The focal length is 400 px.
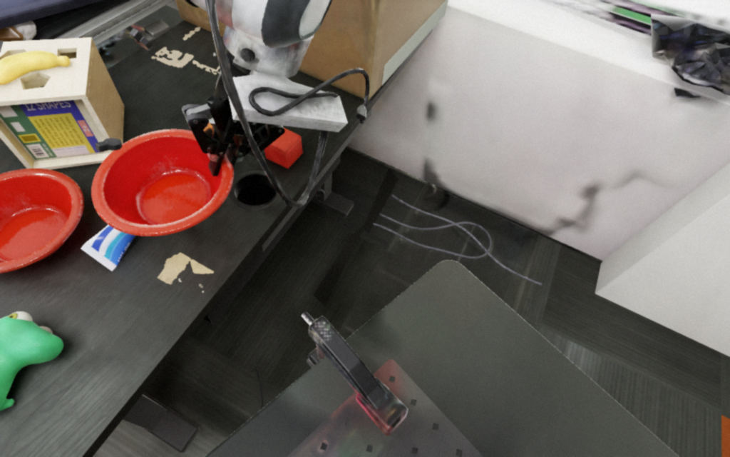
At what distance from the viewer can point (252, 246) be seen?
2.066 feet

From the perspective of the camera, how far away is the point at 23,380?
496 mm

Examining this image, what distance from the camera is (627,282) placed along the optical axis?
1364 mm

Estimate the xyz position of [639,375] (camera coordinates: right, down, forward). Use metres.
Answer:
(0.905, 0.482, 1.329)

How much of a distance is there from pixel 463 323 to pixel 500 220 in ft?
4.388

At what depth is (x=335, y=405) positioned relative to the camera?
32.9 centimetres

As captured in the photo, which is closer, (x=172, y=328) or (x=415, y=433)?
(x=415, y=433)

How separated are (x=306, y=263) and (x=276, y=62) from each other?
41.59 inches

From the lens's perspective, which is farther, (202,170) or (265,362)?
(265,362)

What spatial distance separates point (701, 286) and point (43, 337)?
160.2 centimetres

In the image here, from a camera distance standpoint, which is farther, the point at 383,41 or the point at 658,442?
the point at 383,41

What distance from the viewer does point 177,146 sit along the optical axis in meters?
0.582

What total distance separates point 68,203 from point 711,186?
1.468 m

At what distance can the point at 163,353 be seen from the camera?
0.530 metres

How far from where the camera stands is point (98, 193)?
0.510 m

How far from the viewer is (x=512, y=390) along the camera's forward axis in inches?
13.73

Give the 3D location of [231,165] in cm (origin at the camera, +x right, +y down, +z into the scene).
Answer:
(-18.3, -8.7, 55.4)
